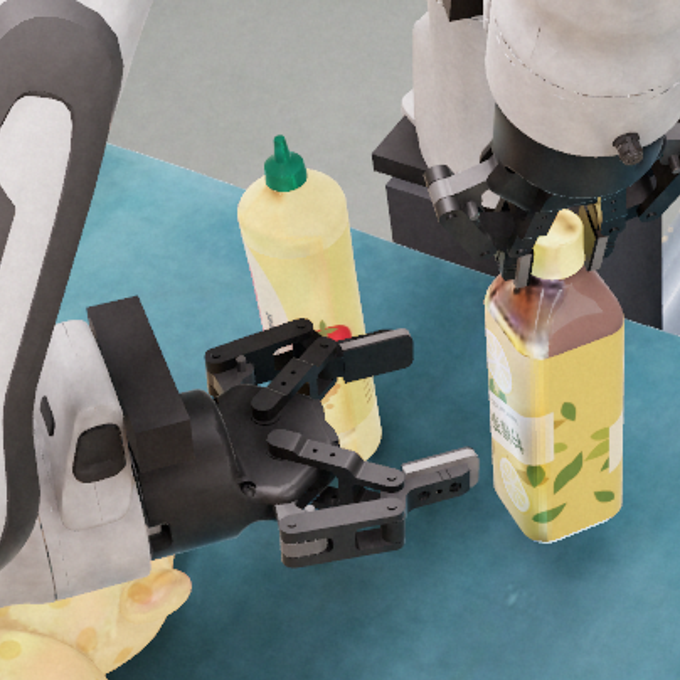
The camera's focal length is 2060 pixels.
**Question:** Looking at the picture, what's the actual width of the yellow drink bottle at (x=531, y=355)?
1) 73mm
2) 130mm
**Answer:** 1

**Question:** Camera-to-yellow drink bottle at (x=531, y=355) range?
1) 1505mm
2) 1015mm
3) 685mm
4) 462mm
**Answer:** 2

